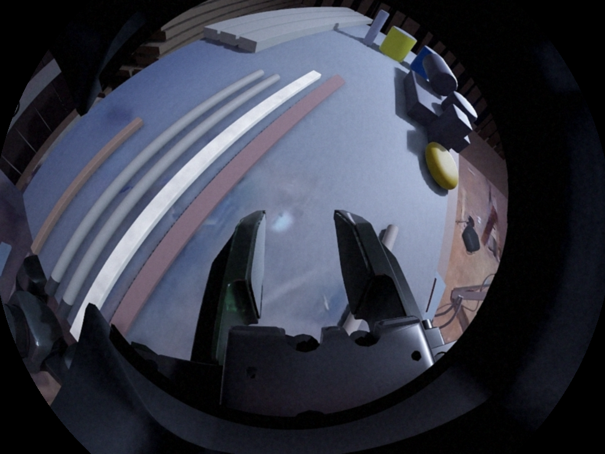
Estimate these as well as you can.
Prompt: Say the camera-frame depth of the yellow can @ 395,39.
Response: about 48.3cm

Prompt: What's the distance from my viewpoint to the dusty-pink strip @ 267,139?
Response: about 25.8cm

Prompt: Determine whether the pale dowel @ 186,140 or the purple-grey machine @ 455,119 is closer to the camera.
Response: the pale dowel

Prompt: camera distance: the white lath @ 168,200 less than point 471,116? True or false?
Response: true

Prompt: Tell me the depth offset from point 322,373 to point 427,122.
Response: about 36.7cm

